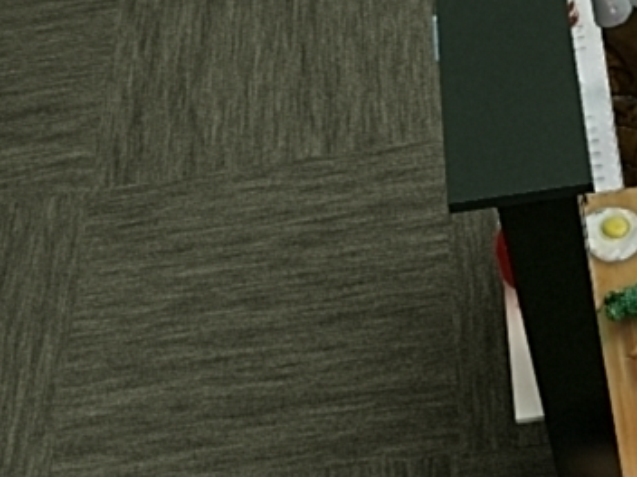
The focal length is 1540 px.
At what distance from the camera does point (96, 291) appear, in metres? Tell me briefly.
Answer: 2.45m, roughly.
Which object, the green broccoli seen at (617, 302) or point (437, 463), has more distance to the camera? Tell me briefly.
Answer: Probably point (437, 463).
Which lies at the greater depth: point (319, 463) or the toy fried egg seen at (625, 232)? Tell me briefly.
Answer: Farther: point (319, 463)
Say how far the toy fried egg seen at (625, 232) is from the gray faucet spout seen at (605, 8). Give it in metres. Tell me briefly.
Answer: Somewhere around 0.24m.
Which is more close to camera, point (578, 22) or point (632, 264)? Answer in a sentence.
Answer: That's point (632, 264).
Which is the more distant of point (415, 181) and the gray faucet spout seen at (605, 8)? Tell me briefly.
Answer: Looks like point (415, 181).
Estimate how far from the lens point (341, 443) is. Give it in metres. Answer in a sentence.
Answer: Point (341, 443) sits about 2.16m away.
What distance separates point (96, 291) from the green broccoli seen at (617, 302), in metres? Tell me briefly.
Answer: ~1.17m
